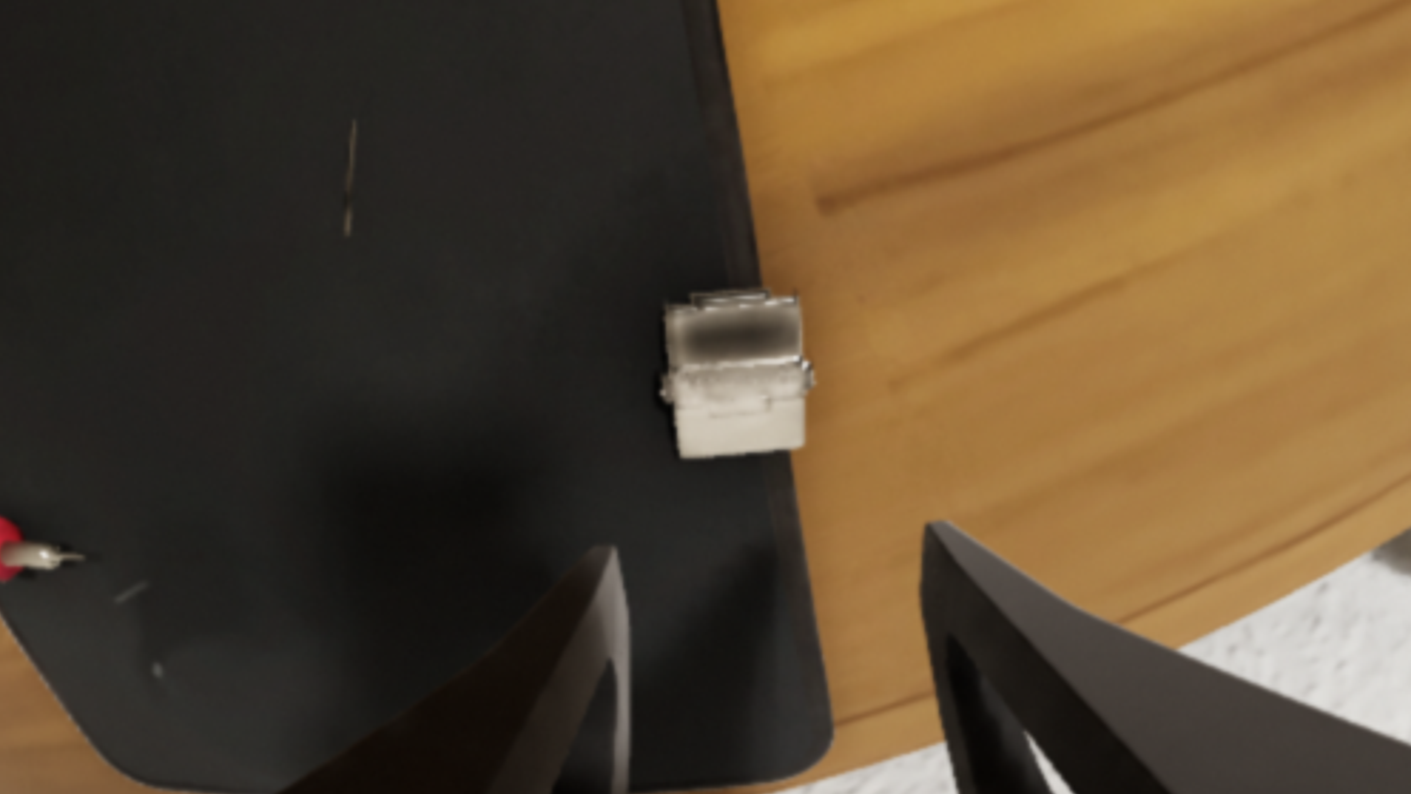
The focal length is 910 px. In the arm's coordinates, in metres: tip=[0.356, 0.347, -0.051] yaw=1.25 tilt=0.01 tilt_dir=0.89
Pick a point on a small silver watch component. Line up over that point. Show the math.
Small silver watch component: pixel (729, 340)
Spot straight below the gripper: (752, 410)
Gap right in the picture ≈ -0.003 m
Gap up in the picture ≈ 0.013 m
Picture right, in the arm's axes = (cos(yaw), sin(yaw)) = (cos(1.25), sin(1.25)) = (0.315, 0.949)
Picture up, in the arm's axes = (-sin(yaw), cos(yaw)) = (-0.949, 0.315)
Move = gap right × picture right + gap up × picture up = -0.003 × (0.315, 0.949) + 0.013 × (-0.949, 0.315) = (-0.013, 0.001) m
New position = tip + move = (0.356, 0.347) + (-0.013, 0.001) = (0.343, 0.348) m
Distance to move = √((-0.013)² + 0.001²) = 0.013 m
Lined up to begin with (within 0.02 m)? 0.013 < 0.02, so yes
